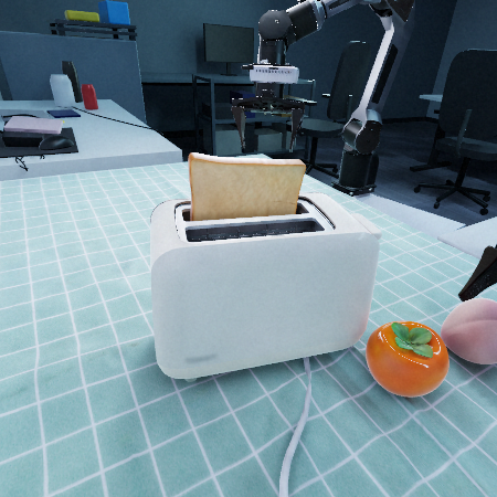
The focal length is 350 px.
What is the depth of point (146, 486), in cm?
28.3
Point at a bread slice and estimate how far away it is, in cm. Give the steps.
Location: (228, 177)
Endpoints: (190, 187), (302, 182)
Size in the image = √((302 − 190)² + (187 − 182)²) = 112 px
True size ≈ 10.9 cm
Depth = focal length × true size ÷ size in the image = 350 × 10.9 ÷ 112 = 34.1 cm
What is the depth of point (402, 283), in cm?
55.6
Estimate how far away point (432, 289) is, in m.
0.544
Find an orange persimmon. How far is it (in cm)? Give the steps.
Location: (418, 361)
Endpoints: (366, 359), (448, 359)
Size in the image = 448 − 366 = 82 px
True size ≈ 7.9 cm
Depth = focal length × true size ÷ size in the image = 350 × 7.9 ÷ 82 = 33.7 cm
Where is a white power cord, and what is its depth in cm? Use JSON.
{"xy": [289, 452], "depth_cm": 28.4}
